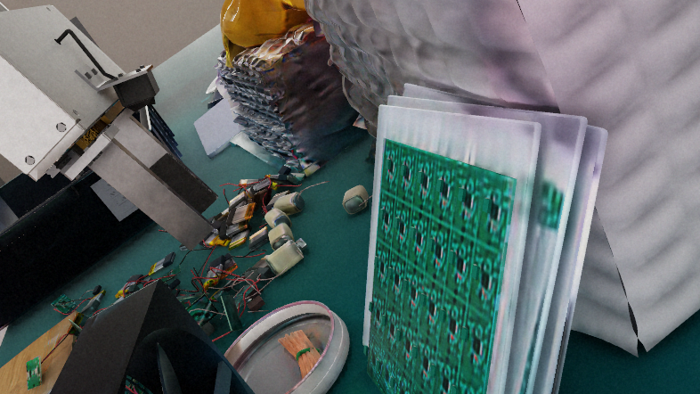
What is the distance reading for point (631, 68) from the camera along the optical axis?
8.40 inches

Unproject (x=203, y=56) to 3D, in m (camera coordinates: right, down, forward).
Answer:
(-0.525, -0.502, 2.192)

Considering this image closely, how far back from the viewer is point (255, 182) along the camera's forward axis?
2.095ft

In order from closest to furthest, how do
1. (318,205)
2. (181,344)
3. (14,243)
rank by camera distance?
(181,344), (318,205), (14,243)

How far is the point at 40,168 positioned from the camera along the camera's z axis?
1.111 ft

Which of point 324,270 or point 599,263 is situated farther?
point 324,270

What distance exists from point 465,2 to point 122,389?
0.600 ft

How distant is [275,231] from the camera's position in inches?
20.65

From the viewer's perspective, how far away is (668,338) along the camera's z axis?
258 mm

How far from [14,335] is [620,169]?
2.364 ft

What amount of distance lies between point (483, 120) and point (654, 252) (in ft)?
0.269

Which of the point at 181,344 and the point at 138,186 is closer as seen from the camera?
the point at 181,344

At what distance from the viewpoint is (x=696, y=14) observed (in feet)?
0.710

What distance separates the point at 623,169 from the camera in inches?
8.75

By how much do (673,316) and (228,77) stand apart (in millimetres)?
631

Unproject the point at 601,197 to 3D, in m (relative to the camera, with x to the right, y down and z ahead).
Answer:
(0.089, 0.000, 0.224)

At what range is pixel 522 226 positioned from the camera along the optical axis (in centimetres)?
20.9
